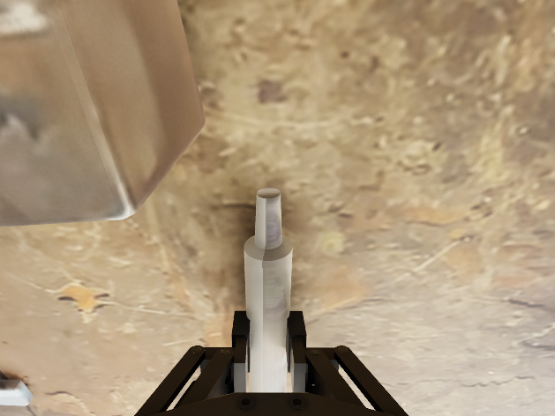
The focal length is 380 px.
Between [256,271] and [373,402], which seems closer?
[373,402]

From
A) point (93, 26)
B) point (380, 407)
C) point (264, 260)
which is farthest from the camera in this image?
point (264, 260)

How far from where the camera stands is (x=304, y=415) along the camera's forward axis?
0.11m

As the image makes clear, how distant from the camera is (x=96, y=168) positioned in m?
0.07

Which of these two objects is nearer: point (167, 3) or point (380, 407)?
point (167, 3)

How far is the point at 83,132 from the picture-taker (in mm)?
64

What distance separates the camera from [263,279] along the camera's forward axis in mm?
141

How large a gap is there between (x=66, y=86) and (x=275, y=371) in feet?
0.49

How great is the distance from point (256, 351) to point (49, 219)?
114 millimetres

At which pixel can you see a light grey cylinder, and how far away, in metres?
[258,264], 0.138 metres

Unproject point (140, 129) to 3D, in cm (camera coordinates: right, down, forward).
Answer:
(-2.7, -1.6, 7.5)

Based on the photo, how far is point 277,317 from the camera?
0.15m

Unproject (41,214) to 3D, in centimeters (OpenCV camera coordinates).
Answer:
(-4.7, 0.1, 7.4)

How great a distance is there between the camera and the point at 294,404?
11.2 centimetres

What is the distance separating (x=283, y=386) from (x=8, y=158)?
0.16m

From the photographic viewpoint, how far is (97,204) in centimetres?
7.2

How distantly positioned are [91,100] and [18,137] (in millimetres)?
16

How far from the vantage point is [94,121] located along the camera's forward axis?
63 millimetres
